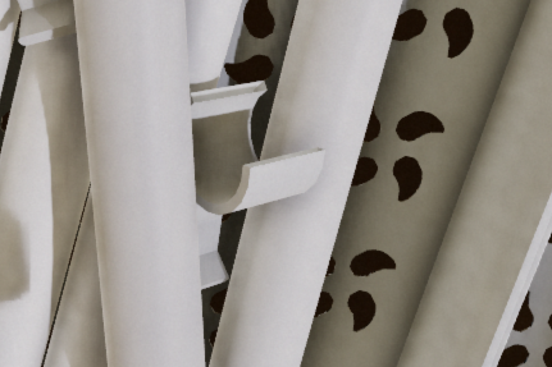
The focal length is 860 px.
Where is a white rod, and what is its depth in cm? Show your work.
Position in the image: (156, 140)
Opposite edges: (85, 133), (192, 127)
Apparent size = √((192 − 85)² + (133 − 127)²) = 107 px
Real size ≈ 1.7 cm
Depth = focal length × real size / apparent size = 860 × 1.7 / 107 = 13.7 cm
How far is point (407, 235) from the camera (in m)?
0.17
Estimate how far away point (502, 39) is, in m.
0.16
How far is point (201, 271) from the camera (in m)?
0.16
